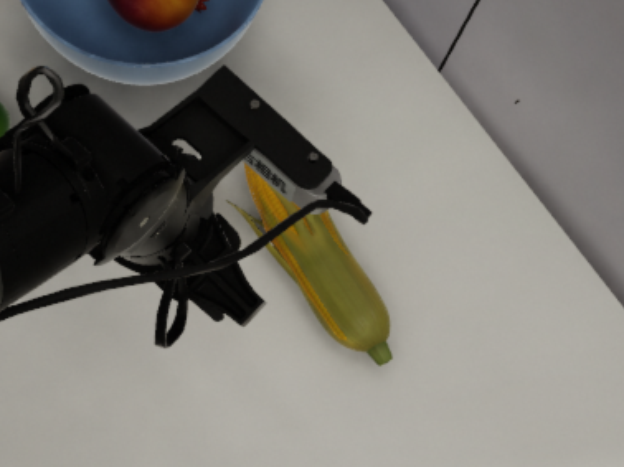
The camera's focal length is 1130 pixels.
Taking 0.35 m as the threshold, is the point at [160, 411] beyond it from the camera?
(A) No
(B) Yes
B
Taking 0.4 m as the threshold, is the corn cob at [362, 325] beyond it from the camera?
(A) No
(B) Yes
B
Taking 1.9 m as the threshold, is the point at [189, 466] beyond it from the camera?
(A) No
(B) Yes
A
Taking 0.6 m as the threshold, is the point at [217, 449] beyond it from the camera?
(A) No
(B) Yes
B
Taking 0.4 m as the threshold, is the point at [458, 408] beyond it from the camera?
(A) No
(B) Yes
B
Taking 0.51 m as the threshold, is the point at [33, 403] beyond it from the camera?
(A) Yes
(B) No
A
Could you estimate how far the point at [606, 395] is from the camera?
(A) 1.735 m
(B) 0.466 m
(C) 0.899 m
C
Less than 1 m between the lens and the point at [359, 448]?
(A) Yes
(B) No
A
